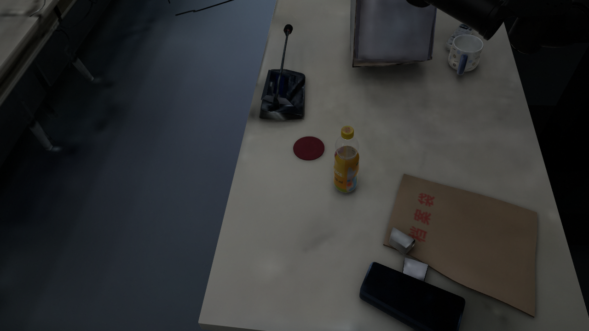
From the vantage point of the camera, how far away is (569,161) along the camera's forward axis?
5.698ft

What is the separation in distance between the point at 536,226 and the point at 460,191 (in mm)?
193

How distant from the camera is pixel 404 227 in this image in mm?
1130

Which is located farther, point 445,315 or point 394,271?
point 394,271

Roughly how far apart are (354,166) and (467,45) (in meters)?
0.704

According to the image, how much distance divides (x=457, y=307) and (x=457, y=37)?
0.905 meters

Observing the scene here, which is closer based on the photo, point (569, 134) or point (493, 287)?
point (493, 287)

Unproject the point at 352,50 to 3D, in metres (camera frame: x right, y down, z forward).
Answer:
(0.181, -0.358, 1.415)

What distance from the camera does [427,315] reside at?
37.65 inches

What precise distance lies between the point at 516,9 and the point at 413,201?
510 mm

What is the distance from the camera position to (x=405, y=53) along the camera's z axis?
1.399 m

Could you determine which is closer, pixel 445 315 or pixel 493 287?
pixel 445 315

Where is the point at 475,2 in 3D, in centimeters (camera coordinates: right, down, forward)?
(37.5, -33.9, 94.1)

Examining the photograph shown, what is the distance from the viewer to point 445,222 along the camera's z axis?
3.723 feet

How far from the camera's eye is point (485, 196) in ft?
3.862

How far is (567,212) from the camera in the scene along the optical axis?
5.393 ft

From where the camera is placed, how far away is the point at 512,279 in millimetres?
1033

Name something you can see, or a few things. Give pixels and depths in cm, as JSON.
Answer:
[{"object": "small silvery-white block", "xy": [399, 237], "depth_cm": 107.9}, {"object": "brown file envelope", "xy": [453, 225], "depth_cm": 112.9}, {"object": "bottle", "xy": [344, 164], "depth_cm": 111.4}, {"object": "red round coaster", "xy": [303, 150], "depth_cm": 130.9}, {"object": "black elongated box", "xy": [430, 305], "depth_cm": 97.0}, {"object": "white mug", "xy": [462, 61], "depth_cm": 142.3}]
